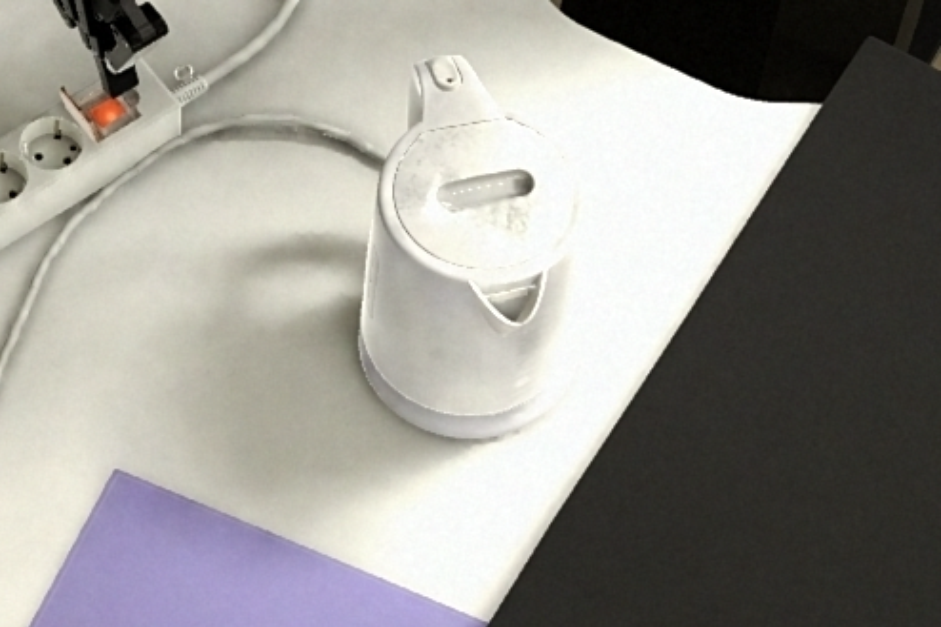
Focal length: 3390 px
Query: How broad is the white electric kettle at x=505, y=199?
A. 1.5 ft
B. 0.6 ft
C. 0.4 ft
D. 1.0 ft
Result: C. 0.4 ft
Query: The white electric kettle at x=505, y=199, length end to end?
A. 0.3 ft
B. 0.6 ft
C. 0.1 ft
D. 1.4 ft
Result: B. 0.6 ft
Query: Say how far the white electric kettle at x=505, y=199 is from the kettle cord at x=117, y=182.
A. 1.7 ft
B. 2.8 ft
C. 1.0 ft
D. 4.7 ft
Result: C. 1.0 ft
